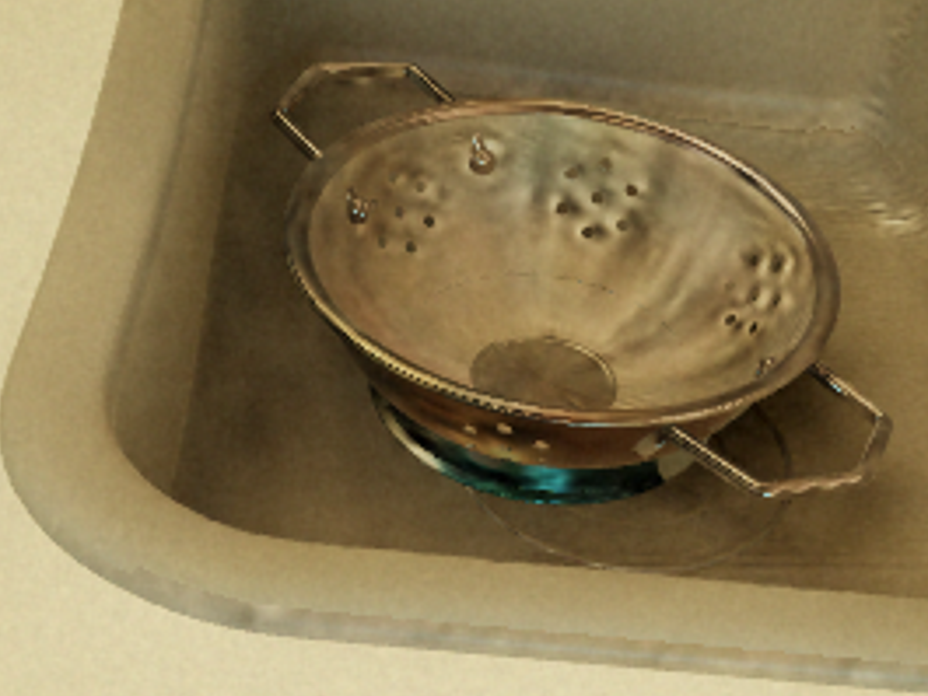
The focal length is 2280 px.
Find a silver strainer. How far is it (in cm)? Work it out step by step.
Location: (537, 386)
Opposite edges: (284, 243), (822, 360)
Size in pixels = sqrt((822 - 284)^2 + (360 - 243)^2) = 551 px
Physical size ≈ 9.5 cm
Distance = focal length * physical size / size in pixels = 2280 * 9.5 / 551 = 39.3 cm
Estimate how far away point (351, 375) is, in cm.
42.1
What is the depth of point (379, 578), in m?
0.28
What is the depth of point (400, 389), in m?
0.38
